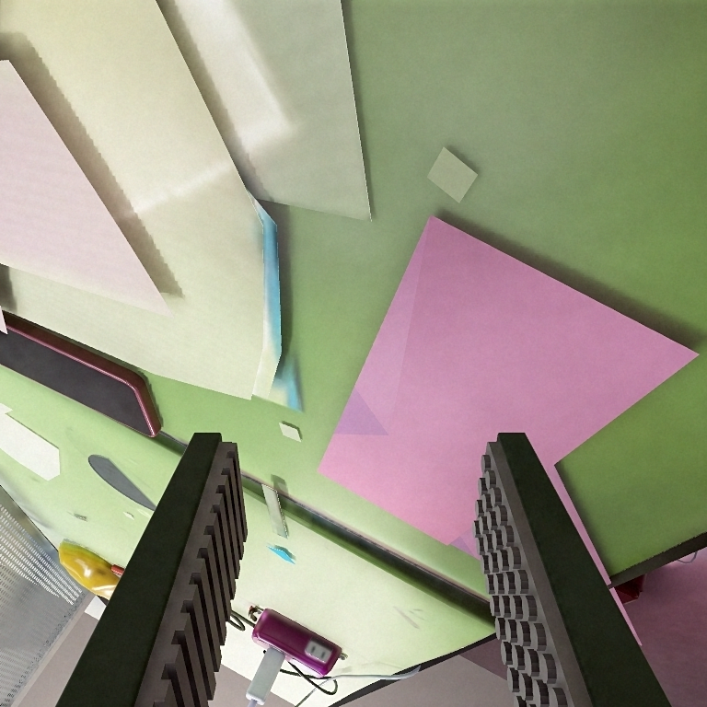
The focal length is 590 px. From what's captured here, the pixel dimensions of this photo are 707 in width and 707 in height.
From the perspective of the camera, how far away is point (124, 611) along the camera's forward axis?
0.232 feet

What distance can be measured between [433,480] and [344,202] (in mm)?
158

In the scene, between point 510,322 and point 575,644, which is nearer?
point 575,644

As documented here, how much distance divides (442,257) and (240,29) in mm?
86

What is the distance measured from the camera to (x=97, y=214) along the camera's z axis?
225mm

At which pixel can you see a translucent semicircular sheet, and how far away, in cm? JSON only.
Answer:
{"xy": [117, 481], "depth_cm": 55.3}

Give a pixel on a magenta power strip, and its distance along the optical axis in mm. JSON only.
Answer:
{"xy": [326, 654], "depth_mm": 671}

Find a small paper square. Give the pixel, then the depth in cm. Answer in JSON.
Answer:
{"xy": [449, 180], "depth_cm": 16.6}

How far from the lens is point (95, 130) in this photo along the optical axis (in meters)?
0.204

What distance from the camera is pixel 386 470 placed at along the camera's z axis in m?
0.307

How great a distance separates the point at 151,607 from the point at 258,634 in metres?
0.679

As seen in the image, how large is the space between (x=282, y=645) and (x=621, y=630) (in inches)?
26.99

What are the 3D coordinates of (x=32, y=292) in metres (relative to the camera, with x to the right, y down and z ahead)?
(-0.175, -0.033, 0.320)

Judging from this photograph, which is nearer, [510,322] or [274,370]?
[510,322]

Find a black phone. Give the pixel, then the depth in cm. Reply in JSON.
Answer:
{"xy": [65, 370], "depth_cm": 38.5}

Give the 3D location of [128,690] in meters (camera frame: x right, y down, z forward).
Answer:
(-0.024, 0.036, 0.062)

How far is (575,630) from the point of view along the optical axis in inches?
2.70

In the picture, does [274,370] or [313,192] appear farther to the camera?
[274,370]

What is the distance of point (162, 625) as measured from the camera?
0.070m

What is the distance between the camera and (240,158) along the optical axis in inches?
7.60

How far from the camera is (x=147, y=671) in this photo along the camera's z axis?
0.065 meters
